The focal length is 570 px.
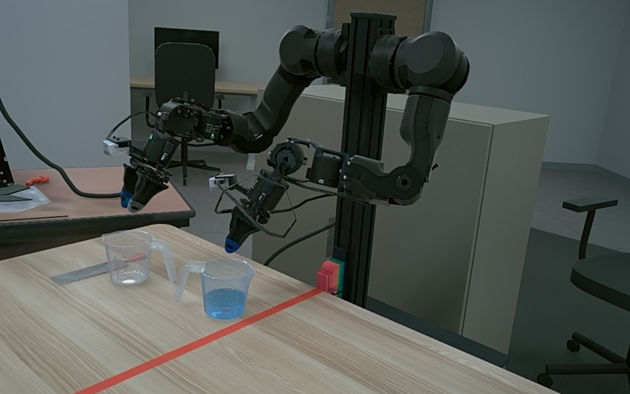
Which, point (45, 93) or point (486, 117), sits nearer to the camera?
point (486, 117)

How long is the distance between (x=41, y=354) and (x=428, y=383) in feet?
1.942

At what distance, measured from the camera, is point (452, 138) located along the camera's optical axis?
156.9cm

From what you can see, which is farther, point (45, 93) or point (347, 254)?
point (45, 93)

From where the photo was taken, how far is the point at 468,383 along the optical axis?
0.874 metres

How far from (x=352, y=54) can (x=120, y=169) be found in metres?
1.117

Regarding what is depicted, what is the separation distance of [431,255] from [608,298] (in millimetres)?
749

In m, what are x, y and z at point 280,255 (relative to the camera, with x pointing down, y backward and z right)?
(0.216, -2.118, -0.127)

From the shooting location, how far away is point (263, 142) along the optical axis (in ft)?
4.150

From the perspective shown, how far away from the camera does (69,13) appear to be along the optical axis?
8.391 ft

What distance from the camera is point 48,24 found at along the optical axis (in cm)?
250.0

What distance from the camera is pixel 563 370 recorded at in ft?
7.071

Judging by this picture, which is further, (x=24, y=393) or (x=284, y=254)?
(x=284, y=254)

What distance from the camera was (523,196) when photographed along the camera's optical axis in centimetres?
178.4

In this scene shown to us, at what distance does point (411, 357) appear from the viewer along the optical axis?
933 mm

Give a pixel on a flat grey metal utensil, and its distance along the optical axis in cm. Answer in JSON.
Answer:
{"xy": [96, 270], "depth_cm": 117.0}

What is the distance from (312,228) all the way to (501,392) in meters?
1.181

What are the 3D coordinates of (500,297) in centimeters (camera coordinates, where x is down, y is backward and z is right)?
(32.4, -183.9, 59.7)

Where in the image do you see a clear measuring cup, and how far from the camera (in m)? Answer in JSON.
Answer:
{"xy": [227, 298], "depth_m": 0.986}
